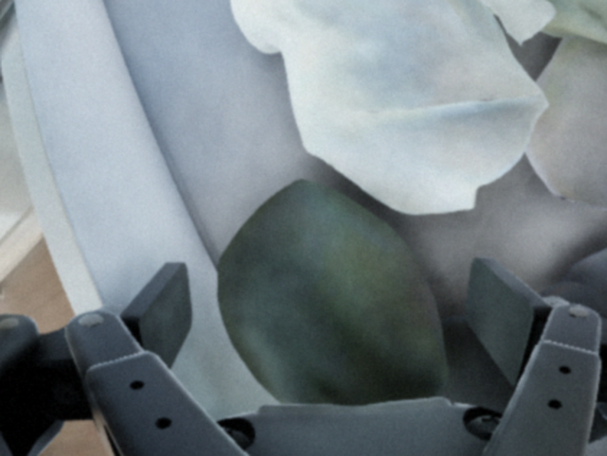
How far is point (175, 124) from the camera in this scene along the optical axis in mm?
176

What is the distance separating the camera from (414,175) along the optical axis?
11.3cm

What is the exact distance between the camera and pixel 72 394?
68mm

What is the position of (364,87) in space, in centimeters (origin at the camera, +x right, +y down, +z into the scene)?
(1.5, -3.5, 9.6)

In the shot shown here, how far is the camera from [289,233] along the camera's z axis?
0.387 feet

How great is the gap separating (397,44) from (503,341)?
0.263 feet

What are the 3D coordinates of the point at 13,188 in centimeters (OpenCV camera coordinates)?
(-19.2, -2.2, 21.8)

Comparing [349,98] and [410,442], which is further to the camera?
[349,98]

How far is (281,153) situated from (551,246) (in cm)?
11.4

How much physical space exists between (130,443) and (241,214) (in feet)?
0.445

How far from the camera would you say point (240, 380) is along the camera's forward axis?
153mm

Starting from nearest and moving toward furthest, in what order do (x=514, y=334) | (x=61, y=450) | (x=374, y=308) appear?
(x=514, y=334), (x=374, y=308), (x=61, y=450)

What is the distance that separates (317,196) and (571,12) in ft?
0.323

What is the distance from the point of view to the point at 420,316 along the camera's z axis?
124 millimetres

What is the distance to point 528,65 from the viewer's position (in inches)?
5.09

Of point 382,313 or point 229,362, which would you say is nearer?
point 382,313

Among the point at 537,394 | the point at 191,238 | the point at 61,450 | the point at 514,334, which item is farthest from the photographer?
the point at 61,450

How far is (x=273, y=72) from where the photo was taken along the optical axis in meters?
0.160

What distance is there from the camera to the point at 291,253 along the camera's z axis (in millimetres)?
113

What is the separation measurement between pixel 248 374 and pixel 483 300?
10.0 centimetres

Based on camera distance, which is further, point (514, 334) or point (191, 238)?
point (191, 238)

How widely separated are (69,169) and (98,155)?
0.019m

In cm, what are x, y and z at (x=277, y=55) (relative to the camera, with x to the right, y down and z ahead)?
(-1.1, -7.2, 15.9)
